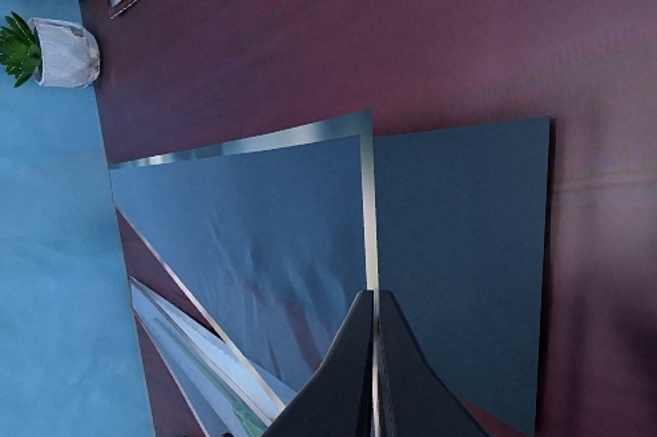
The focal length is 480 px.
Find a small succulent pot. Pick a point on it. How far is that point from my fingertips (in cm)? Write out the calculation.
Where the fingertips would meet: at (375, 309), depth ≈ 11.2 cm
Small succulent pot: at (64, 44), depth ≈ 41.8 cm
Forward = object depth - fingertip depth = 41.8 - 11.2 = 30.6 cm
Right of the fingertips ≈ -28.1 cm
Down from the fingertips ≈ -18.0 cm
Distance = √(forward² + right² + down²) = √(30.6² + (-28.1)² + (-18.0)²) = 45.3 cm
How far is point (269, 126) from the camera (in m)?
0.270
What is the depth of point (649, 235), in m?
0.141
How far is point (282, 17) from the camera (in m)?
0.246
